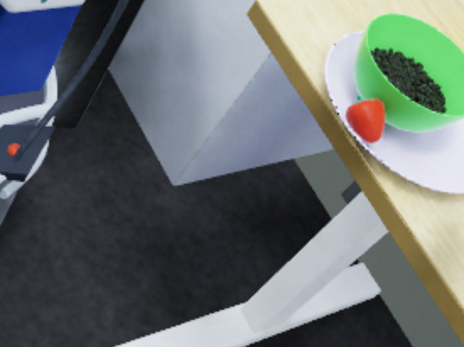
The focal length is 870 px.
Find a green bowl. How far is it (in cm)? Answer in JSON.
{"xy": [419, 120], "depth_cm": 97.8}
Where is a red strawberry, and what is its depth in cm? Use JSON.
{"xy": [372, 127], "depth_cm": 96.8}
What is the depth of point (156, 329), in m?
1.71
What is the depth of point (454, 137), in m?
1.07
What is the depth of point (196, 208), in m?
1.93
